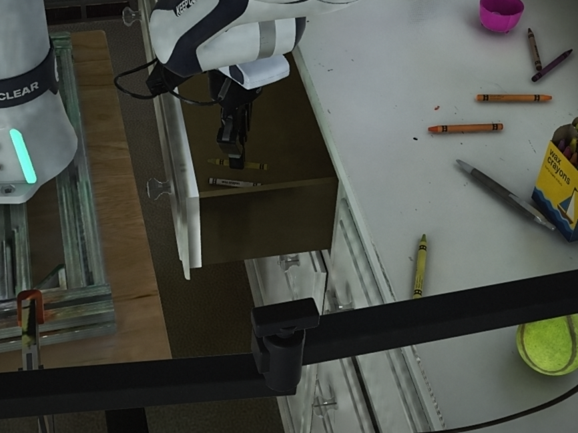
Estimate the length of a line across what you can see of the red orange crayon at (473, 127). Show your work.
Physical size ≈ 9.0 cm
Opposite edges: (427, 129), (503, 126)
Apparent size = √((503 - 427)² + (129 - 126)²) = 76 px
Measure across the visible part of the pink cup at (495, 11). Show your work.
Physical size ≈ 5.5 cm
Opposite edges: (479, 8), (520, 16)
Apparent size = √((520 - 479)² + (16 - 8)²) = 42 px
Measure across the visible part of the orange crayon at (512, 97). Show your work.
Physical size ≈ 9.4 cm
Opposite edges: (476, 97), (551, 97)
Apparent size = 551 - 476 = 75 px
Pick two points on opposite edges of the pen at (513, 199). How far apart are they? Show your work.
Physical size ≈ 13.6 cm
Opposite edges: (455, 160), (555, 228)
Apparent size = √((555 - 455)² + (228 - 160)²) = 121 px
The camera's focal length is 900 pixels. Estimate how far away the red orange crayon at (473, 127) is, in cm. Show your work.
Depth = focal length · physical size / apparent size = 900 · 9.0 / 76 = 106.6 cm
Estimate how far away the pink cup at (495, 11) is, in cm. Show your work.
Depth = focal length · physical size / apparent size = 900 · 5.5 / 42 = 117.9 cm
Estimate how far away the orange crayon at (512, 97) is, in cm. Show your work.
Depth = focal length · physical size / apparent size = 900 · 9.4 / 75 = 112.8 cm
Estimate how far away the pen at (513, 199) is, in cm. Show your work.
Depth = focal length · physical size / apparent size = 900 · 13.6 / 121 = 101.2 cm
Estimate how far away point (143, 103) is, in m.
2.495
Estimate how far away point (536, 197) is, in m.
0.984
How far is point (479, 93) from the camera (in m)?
1.132
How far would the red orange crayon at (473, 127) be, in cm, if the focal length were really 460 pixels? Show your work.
Depth = focal length · physical size / apparent size = 460 · 9.0 / 76 = 54.5 cm
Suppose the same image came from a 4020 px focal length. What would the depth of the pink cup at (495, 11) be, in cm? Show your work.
Depth = focal length · physical size / apparent size = 4020 · 5.5 / 42 = 526.4 cm
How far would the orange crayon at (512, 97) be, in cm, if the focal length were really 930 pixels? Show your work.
Depth = focal length · physical size / apparent size = 930 · 9.4 / 75 = 116.6 cm
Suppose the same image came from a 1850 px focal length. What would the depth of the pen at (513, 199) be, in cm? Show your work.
Depth = focal length · physical size / apparent size = 1850 · 13.6 / 121 = 207.9 cm
